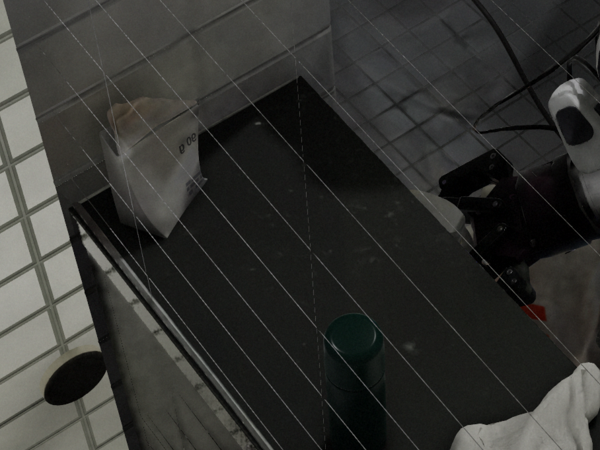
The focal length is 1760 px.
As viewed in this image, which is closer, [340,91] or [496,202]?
[496,202]

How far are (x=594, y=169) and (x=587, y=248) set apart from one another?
0.637m

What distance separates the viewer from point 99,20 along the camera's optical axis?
1.219 meters

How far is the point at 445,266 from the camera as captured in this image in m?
1.289

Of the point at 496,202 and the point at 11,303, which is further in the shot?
the point at 11,303

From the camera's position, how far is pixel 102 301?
1.443 m

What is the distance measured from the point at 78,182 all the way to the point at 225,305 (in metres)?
0.152

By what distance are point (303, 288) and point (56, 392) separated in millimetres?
567

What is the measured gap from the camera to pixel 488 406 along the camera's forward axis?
1219 millimetres

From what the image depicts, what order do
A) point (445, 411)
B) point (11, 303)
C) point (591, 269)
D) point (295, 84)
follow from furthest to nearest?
point (591, 269) > point (11, 303) > point (295, 84) > point (445, 411)

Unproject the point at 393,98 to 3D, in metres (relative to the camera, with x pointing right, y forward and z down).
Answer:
(0.137, 2.572, -0.186)

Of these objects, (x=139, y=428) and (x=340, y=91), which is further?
(x=340, y=91)

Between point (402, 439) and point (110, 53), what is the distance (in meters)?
0.341

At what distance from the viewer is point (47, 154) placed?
128.2 cm

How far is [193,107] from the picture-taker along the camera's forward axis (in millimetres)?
1278

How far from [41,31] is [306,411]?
0.319 m

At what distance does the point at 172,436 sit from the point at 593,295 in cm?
75.3

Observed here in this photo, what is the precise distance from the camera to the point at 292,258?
1.301 m

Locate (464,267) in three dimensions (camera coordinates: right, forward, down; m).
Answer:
(0.120, 1.288, 0.031)

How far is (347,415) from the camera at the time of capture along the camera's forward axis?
1147 millimetres

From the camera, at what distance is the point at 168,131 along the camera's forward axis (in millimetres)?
1272

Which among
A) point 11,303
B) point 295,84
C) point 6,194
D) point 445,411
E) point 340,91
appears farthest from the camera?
point 340,91

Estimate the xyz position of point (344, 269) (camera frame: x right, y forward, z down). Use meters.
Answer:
(0.033, 1.293, 0.033)
